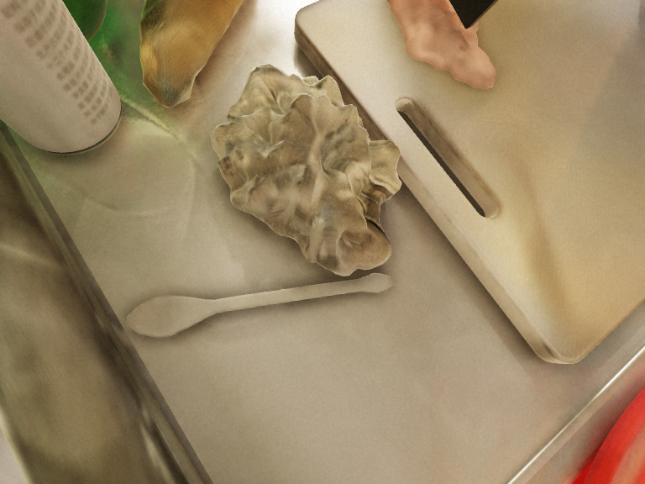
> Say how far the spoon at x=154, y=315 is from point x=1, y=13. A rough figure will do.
0.14 meters
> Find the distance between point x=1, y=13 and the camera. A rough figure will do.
0.14 meters
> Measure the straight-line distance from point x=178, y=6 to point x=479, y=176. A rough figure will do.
0.21 meters
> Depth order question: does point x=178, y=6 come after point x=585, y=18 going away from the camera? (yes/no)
no
